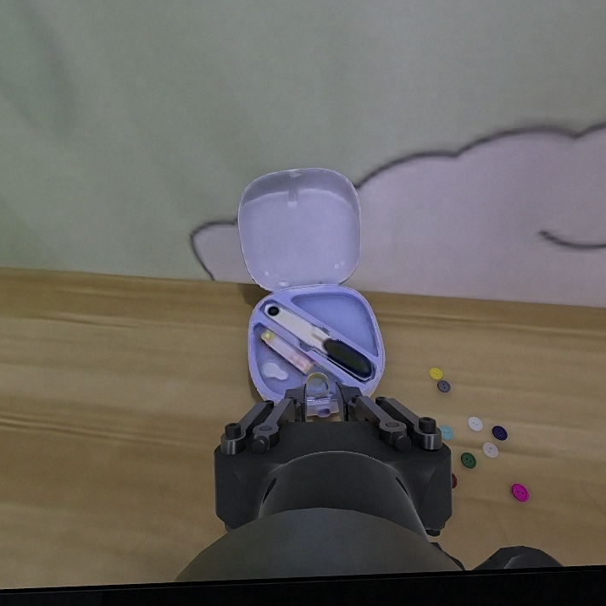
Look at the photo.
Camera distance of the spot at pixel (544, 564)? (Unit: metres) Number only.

0.074

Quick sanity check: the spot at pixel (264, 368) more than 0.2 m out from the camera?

yes

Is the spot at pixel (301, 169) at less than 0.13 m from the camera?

no

